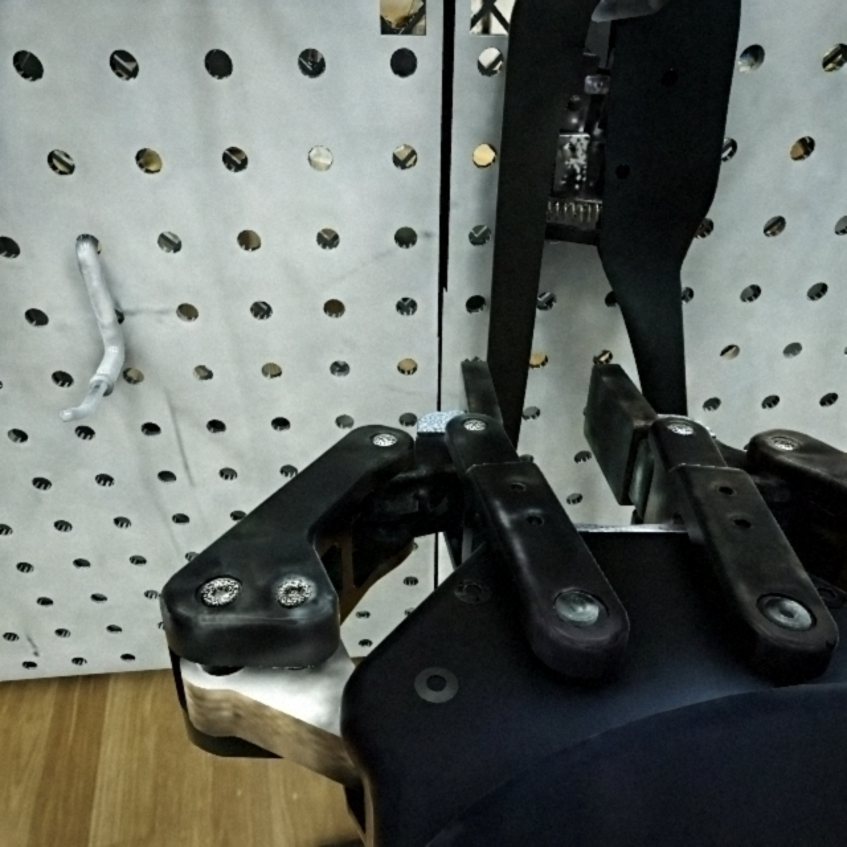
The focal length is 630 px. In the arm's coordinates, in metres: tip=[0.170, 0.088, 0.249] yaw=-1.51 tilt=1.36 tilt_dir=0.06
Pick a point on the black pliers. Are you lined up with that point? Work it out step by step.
Black pliers: at (670, 133)
Where the gripper would land, going straight down: (484, 752)
Gap right in the image ≈ 0.031 m
Gap up in the image ≈ 0.031 m
Image right, in the arm's axes = (cos(yaw), sin(yaw)) = (cos(-1.51), sin(-1.51)) = (0.061, -0.998)
Image up, in the arm's axes = (-sin(yaw), cos(yaw)) = (0.998, 0.061)
Move = gap right × image right + gap up × image up = 0.031 × (0.061, -0.998) + 0.031 × (0.998, 0.061) = (0.033, -0.029) m
Target = tip + move = (0.170, 0.088) + (0.033, -0.029) = (0.203, 0.059) m
Distance to move = √(0.033² + (-0.029)²) = 0.044 m
Lined up (within 0.02 m)? 0.044 ≥ 0.02, so no
